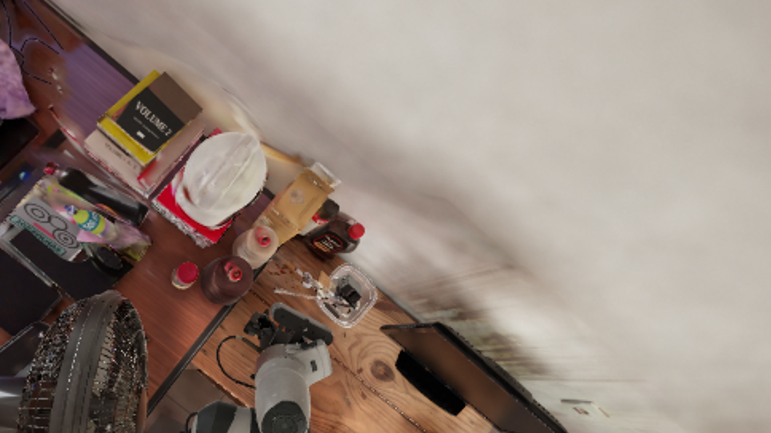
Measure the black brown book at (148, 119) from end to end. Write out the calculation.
Real span ≈ 21.0 cm
Edge pixels: (129, 137), (183, 90)
Apparent span = sqrt((183 - 129)^2 + (137 - 90)^2) = 72 px
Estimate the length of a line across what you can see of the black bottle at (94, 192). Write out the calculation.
Real span ≈ 27.3 cm
Edge pixels: (54, 170), (144, 219)
Apparent span = sqrt((144 - 54)^2 + (219 - 170)^2) = 102 px
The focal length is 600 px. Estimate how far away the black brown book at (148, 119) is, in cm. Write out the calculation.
Depth = focal length * real span / apparent span = 600 * 21.0 / 72 = 175.0 cm
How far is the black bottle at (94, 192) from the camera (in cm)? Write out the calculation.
Depth = focal length * real span / apparent span = 600 * 27.3 / 102 = 160.6 cm
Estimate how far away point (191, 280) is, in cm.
166.5
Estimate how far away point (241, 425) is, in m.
0.95
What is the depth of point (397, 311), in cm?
203.9
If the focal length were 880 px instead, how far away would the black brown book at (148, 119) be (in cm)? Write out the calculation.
Depth = focal length * real span / apparent span = 880 * 21.0 / 72 = 256.7 cm
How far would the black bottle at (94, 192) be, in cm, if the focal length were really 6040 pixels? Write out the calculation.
Depth = focal length * real span / apparent span = 6040 * 27.3 / 102 = 1616.6 cm
